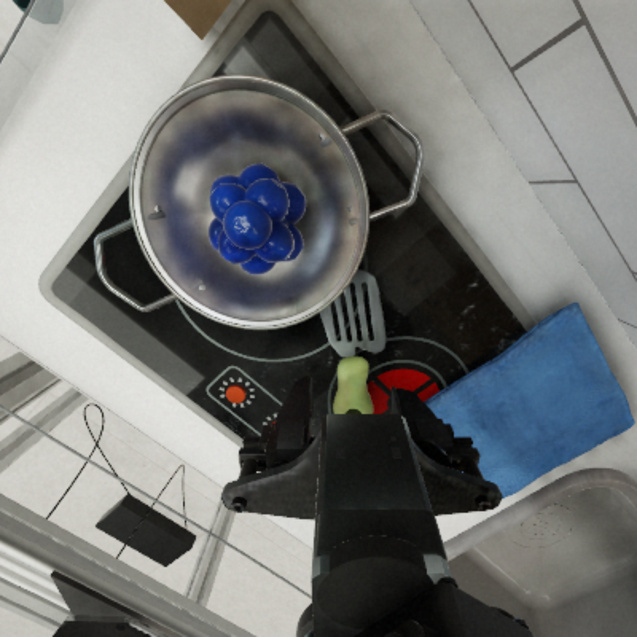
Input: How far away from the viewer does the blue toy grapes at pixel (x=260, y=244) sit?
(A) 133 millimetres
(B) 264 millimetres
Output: (A) 133 millimetres
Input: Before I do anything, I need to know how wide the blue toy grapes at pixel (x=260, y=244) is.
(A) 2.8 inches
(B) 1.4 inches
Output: (B) 1.4 inches
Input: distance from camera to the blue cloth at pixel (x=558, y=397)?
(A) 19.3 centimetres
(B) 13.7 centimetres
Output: (A) 19.3 centimetres
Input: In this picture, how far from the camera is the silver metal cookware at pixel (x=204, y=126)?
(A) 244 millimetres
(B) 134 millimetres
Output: (B) 134 millimetres
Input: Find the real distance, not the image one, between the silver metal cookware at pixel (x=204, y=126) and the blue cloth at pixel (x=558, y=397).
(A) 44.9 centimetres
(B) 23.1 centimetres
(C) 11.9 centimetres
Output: (B) 23.1 centimetres
